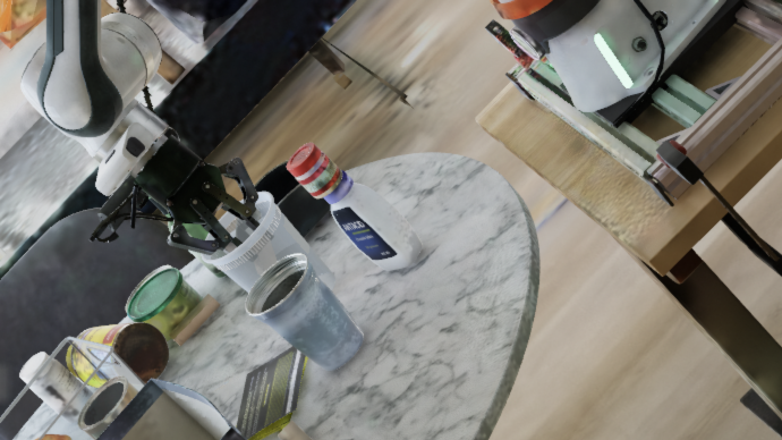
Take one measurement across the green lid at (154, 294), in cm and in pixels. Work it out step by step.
True span ≈ 8.9 cm
Edge pixels: (130, 319), (178, 271)
Span in the image = sqrt((178 - 130)^2 + (319 - 271)^2) = 68 px
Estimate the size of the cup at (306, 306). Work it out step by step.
True span ≈ 14.3 cm
Edge pixels: (262, 274), (360, 345)
Span in the image = sqrt((360 - 262)^2 + (345 - 274)^2) = 121 px
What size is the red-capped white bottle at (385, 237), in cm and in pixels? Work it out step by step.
True span ≈ 11.8 cm
Edge pixels: (344, 196), (412, 264)
Span in the image = sqrt((412 - 344)^2 + (264 - 196)^2) = 96 px
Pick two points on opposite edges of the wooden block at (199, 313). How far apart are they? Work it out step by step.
True span ≈ 7.5 cm
Edge pixels: (174, 340), (214, 299)
Span in the image = sqrt((214 - 174)^2 + (340 - 299)^2) = 57 px
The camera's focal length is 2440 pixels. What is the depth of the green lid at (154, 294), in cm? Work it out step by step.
Distance = focal length * true span / span in the image = 2440 * 8.9 / 68 = 319.4 cm
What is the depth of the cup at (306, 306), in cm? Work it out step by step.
Distance = focal length * true span / span in the image = 2440 * 14.3 / 121 = 288.4 cm
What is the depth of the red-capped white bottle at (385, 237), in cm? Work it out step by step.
Distance = focal length * true span / span in the image = 2440 * 11.8 / 96 = 299.9 cm
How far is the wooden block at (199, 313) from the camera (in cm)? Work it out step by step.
Distance = focal length * true span / span in the image = 2440 * 7.5 / 57 = 321.1 cm
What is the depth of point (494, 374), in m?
2.586
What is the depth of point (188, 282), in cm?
332.0
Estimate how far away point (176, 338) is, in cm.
318.1
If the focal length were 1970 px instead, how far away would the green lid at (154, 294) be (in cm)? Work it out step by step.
Distance = focal length * true span / span in the image = 1970 * 8.9 / 68 = 257.8 cm
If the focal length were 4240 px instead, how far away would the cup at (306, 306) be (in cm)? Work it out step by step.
Distance = focal length * true span / span in the image = 4240 * 14.3 / 121 = 501.1 cm
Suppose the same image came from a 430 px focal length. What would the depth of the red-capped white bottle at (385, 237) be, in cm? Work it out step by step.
Distance = focal length * true span / span in the image = 430 * 11.8 / 96 = 52.9 cm
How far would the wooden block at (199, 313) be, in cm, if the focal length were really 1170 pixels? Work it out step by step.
Distance = focal length * true span / span in the image = 1170 * 7.5 / 57 = 153.9 cm
